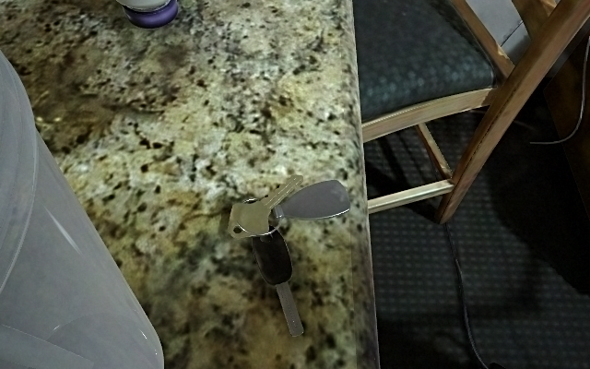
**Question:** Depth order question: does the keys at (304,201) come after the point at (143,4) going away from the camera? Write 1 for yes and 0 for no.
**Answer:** 0

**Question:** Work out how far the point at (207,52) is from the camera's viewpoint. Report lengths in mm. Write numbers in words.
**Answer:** Three hundred twenty-three millimetres

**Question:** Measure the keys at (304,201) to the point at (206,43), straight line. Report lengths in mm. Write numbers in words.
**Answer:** One hundred fifty-one millimetres

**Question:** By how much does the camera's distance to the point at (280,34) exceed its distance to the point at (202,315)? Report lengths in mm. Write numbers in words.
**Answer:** One hundred eight millimetres

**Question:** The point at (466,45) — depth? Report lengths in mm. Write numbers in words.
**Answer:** Eight hundred twenty-four millimetres

